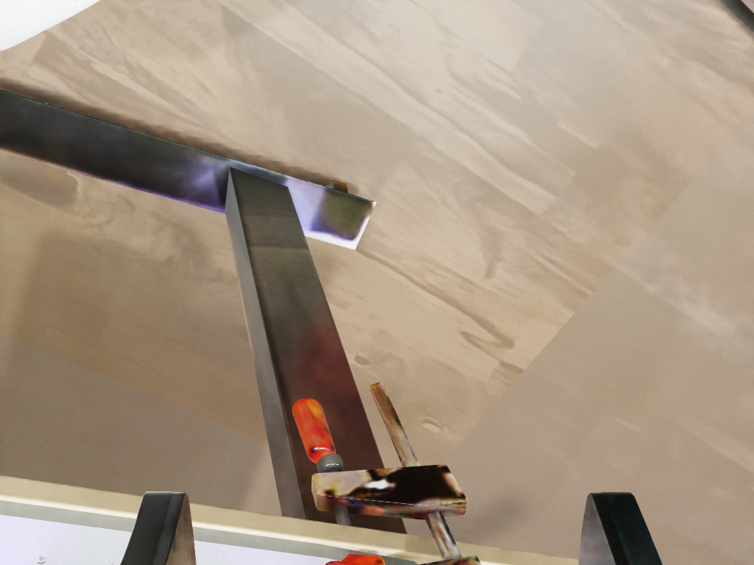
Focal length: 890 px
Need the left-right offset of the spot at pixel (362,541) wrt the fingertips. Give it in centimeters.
left by 1.1 cm
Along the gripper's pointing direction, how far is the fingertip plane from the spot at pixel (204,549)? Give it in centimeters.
28.1 cm
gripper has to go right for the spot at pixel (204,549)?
no
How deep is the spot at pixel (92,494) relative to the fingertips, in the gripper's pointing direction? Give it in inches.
11.4 in
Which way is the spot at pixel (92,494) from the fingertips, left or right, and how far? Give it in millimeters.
left by 164 mm
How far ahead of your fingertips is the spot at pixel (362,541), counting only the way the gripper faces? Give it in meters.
0.320 m
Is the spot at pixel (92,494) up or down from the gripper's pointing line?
down
